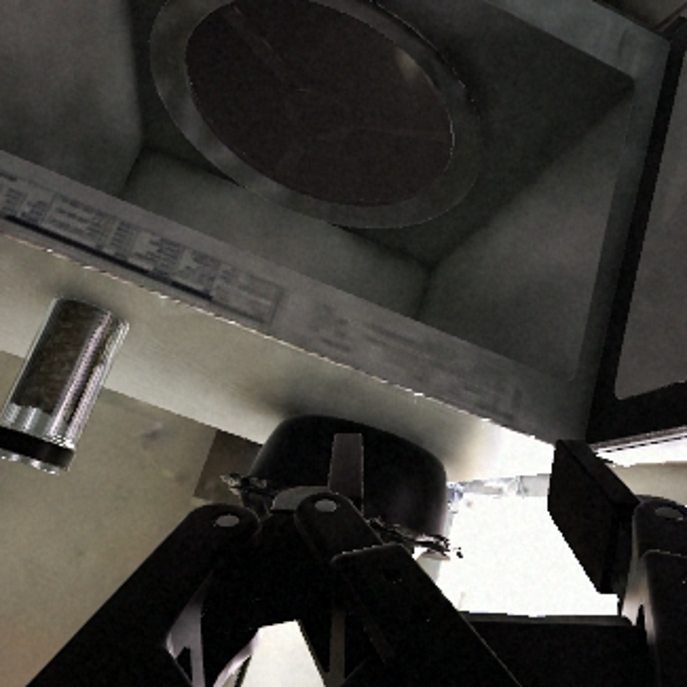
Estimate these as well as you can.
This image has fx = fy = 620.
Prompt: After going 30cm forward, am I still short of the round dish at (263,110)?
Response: yes

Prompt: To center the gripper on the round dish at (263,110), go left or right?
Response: left

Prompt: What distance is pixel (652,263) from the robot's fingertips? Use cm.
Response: approx. 22.4cm

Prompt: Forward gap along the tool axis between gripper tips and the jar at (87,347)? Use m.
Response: approx. 0.163m

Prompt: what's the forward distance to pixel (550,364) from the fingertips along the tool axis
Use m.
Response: approx. 0.206m

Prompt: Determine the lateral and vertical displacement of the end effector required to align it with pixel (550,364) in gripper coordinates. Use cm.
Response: 9.2cm right, 2.9cm down

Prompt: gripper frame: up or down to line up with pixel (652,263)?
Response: up

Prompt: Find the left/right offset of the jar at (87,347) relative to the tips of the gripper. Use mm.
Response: 168mm left

